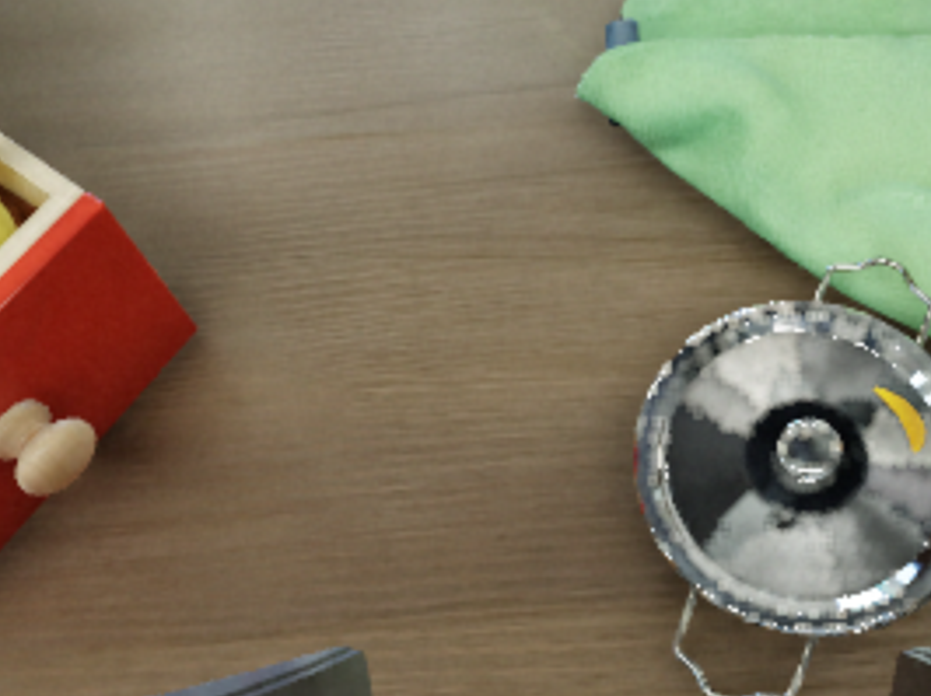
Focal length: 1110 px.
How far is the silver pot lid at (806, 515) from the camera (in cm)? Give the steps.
Actual size ≈ 9.7 cm
Opposite edges: (806, 301), (806, 632)
Size in the image = 632 − 301 = 331 px
Distance from the camera = focal length × actual size / size in the image = 1110 × 9.7 / 331 = 32.5 cm
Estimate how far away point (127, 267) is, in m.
0.311
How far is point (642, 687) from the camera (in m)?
0.325
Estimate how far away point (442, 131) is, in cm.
39.9
